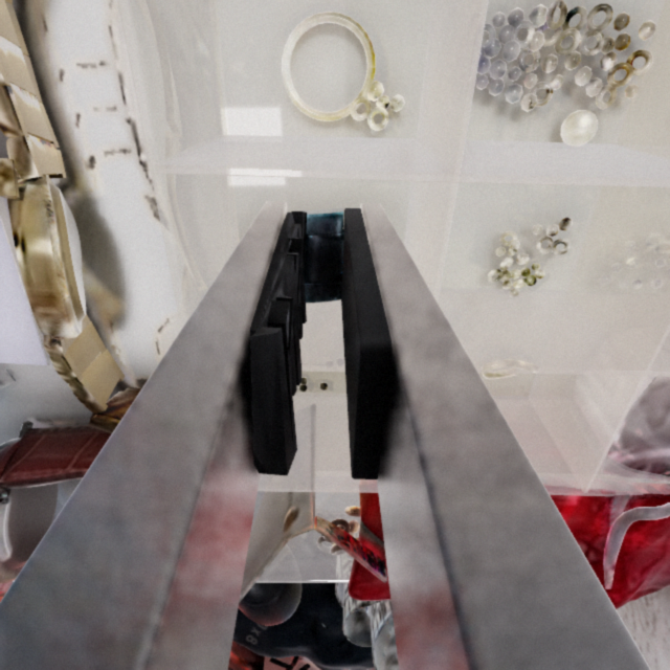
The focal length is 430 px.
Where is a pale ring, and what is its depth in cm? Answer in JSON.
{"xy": [376, 90], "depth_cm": 8.6}
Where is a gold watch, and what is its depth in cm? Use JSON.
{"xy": [52, 289], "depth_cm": 7.8}
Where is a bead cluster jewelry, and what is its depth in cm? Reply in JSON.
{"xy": [514, 49], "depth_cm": 8.1}
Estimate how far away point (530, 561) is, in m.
0.022
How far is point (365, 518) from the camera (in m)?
0.109
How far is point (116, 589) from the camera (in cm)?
2.1
